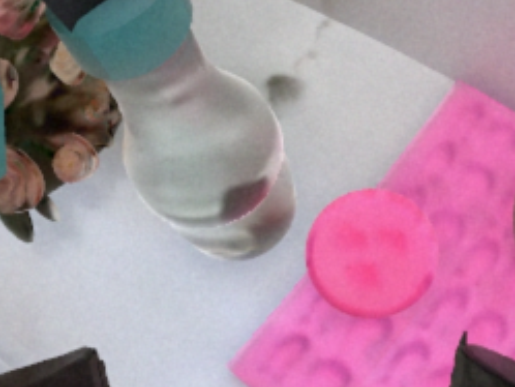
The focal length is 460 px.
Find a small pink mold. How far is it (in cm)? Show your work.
Location: (350, 239)
Endpoints: (306, 253), (438, 253)
Span in the image = 438 - 306 = 132 px
Actual span: about 5.4 cm
Depth = focal length * actual span / span in the image = 460 * 5.4 / 132 = 18.8 cm
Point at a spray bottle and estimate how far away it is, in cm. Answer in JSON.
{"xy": [214, 150], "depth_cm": 12.6}
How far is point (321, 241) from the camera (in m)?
0.185
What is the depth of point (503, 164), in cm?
20.3
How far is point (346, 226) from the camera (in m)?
0.187
